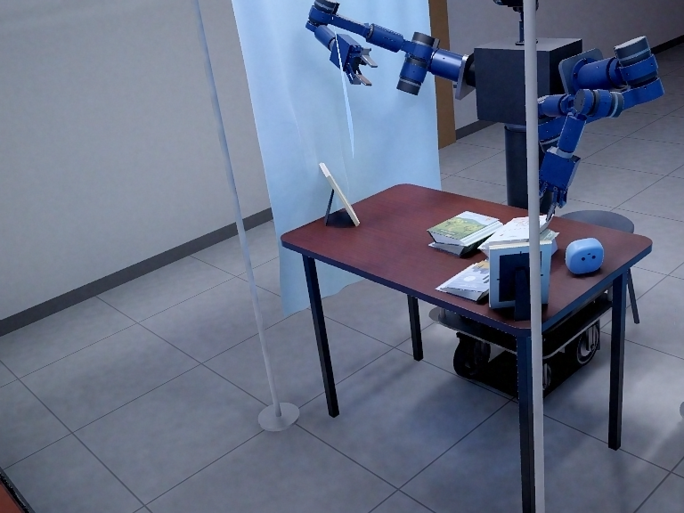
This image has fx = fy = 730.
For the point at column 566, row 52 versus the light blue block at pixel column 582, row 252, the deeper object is the point at column 566, row 52.
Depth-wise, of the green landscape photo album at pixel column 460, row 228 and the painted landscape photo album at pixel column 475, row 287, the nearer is the painted landscape photo album.
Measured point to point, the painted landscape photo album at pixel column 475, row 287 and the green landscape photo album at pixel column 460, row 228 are 0.34 m apart.
